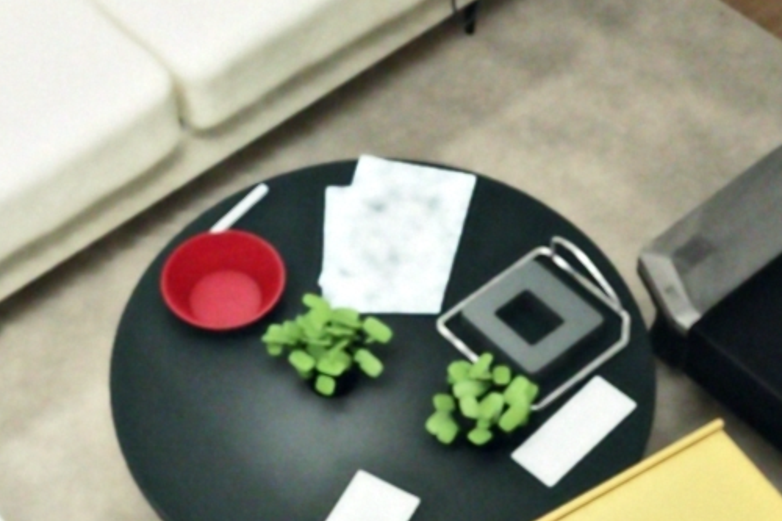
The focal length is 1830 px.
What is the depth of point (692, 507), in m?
2.13
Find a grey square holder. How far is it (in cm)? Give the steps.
Pixel: (568, 344)
Opposite edges: (492, 288), (573, 359)
Size in the image = √((573 − 492)² + (359 − 288)²) = 108 px
Physical size ≈ 13.5 cm
Distance = focal length × physical size / size in the image = 1830 × 13.5 / 108 = 228.8 cm
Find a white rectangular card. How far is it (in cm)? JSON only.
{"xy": [579, 429], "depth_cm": 223.2}
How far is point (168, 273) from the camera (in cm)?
239.4
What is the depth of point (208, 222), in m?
2.51
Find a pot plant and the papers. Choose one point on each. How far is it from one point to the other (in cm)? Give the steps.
Pot plant: pixel (484, 413), depth ≈ 216.5 cm
Papers: pixel (410, 255), depth ≈ 243.4 cm
Offset across the image ≈ 17.0 cm
Depth offset = 243.4 − 216.5 = 26.9 cm
Straight-line distance = √(offset across the image² + depth offset²) = √(17.0² + 26.9²) = 31.8 cm
